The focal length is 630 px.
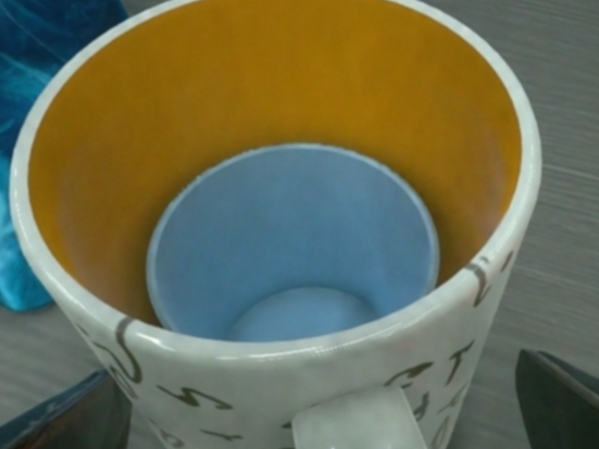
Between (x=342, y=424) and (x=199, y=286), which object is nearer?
(x=342, y=424)

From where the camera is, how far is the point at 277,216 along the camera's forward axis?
185 millimetres

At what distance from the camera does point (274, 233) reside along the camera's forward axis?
0.190 metres

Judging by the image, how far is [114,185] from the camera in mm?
140

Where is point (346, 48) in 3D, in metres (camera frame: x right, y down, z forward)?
(0.011, -0.039, 0.142)

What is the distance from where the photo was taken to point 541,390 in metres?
0.126

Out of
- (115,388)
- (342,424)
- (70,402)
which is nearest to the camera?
(342,424)

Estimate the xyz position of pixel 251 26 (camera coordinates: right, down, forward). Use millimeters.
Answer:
(-10, -43, 140)

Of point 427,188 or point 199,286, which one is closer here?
point 427,188

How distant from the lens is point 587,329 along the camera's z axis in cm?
21.0

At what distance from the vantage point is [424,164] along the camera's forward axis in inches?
6.00

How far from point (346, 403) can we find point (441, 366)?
20mm

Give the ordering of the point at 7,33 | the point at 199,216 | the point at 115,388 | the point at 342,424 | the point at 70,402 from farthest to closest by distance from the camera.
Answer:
the point at 7,33
the point at 199,216
the point at 115,388
the point at 70,402
the point at 342,424

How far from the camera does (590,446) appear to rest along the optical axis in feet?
0.330

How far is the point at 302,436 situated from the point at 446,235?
82 millimetres

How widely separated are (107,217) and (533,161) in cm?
8.9

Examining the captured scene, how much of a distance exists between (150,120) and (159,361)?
0.073 metres

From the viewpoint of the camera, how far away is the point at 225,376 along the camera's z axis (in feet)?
0.278

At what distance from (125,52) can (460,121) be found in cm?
7.0

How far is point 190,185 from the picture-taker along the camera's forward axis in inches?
6.25

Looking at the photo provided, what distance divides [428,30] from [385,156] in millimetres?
42

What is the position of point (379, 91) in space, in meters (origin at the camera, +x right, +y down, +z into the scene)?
(0.019, -0.031, 0.147)

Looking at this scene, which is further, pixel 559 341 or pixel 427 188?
pixel 559 341
